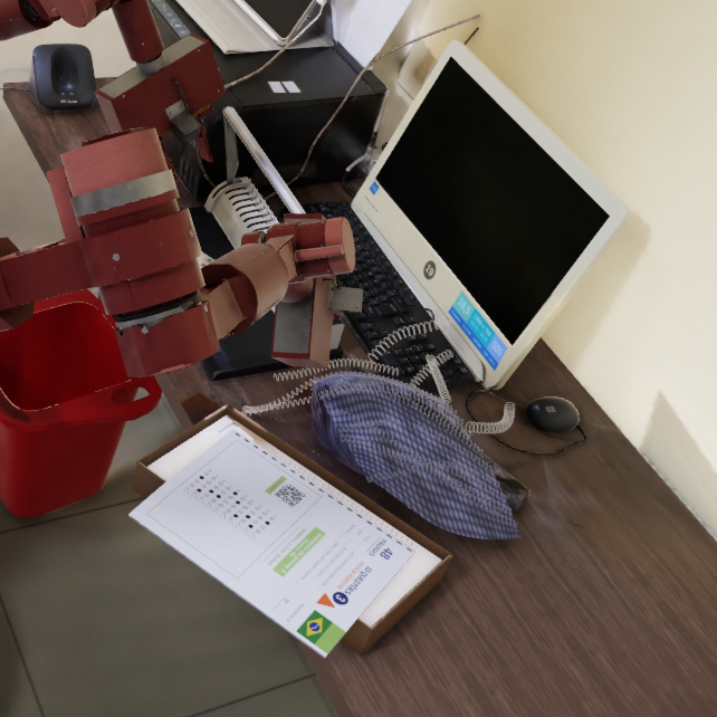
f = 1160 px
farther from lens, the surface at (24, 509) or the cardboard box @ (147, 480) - The surface at (24, 509).
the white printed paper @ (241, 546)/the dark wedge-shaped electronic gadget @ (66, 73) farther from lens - The dark wedge-shaped electronic gadget.
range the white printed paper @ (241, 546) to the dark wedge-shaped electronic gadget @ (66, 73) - 1.0 metres.
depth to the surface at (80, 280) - 0.8 metres.
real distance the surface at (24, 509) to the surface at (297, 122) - 1.0 metres.
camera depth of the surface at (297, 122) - 1.9 metres.
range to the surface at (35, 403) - 2.4 metres.
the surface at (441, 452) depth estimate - 1.5 metres.
